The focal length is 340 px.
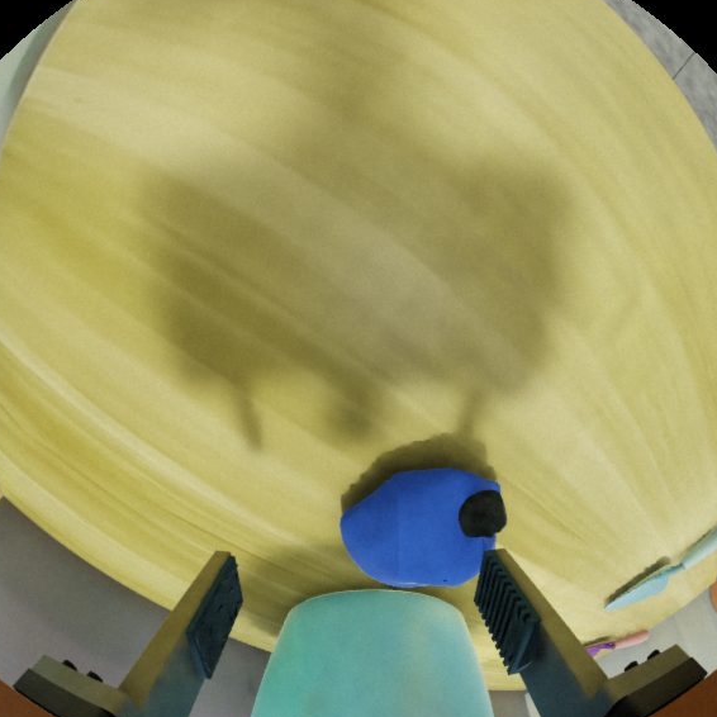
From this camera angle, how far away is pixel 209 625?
0.07 meters

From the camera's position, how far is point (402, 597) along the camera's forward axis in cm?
19.7

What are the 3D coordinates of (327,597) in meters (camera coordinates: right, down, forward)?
(-0.022, 0.173, 0.205)

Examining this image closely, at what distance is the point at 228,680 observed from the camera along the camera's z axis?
227mm

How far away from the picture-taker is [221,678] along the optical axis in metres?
0.23

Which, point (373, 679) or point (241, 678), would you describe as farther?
point (241, 678)

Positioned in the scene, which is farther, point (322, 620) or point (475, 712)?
point (322, 620)

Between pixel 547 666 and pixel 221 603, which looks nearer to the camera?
pixel 547 666

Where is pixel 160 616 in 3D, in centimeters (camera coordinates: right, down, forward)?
(-21.6, 26.7, 24.5)

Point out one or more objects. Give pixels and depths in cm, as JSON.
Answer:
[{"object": "light blue hand trowel", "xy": [702, 547], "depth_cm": 18.8}]

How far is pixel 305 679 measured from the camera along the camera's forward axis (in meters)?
0.14

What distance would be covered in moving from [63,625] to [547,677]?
0.39 meters

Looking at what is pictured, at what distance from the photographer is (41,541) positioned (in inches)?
8.27

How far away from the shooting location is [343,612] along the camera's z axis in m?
0.19

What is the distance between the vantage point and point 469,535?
12.3 centimetres

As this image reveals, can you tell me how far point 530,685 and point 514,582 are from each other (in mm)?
34

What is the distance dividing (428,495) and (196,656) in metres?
0.10

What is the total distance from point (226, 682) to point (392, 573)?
30.1 centimetres
